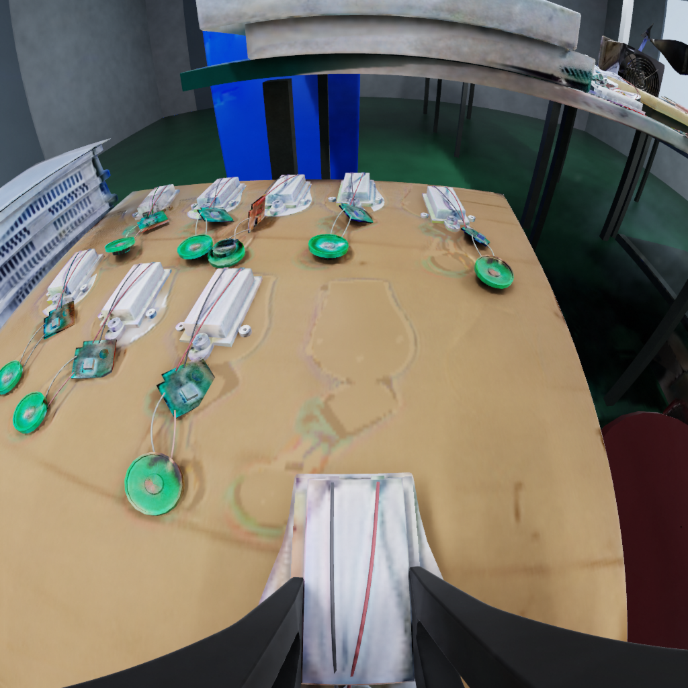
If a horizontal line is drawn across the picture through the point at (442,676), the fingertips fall above it.
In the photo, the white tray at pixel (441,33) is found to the right of the gripper.
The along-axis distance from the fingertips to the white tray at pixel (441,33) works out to 15.6 centimetres.
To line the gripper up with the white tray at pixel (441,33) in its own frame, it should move 8.6 centimetres to the right and 34.3 centimetres up.
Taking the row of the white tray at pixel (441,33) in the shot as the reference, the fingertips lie below it.
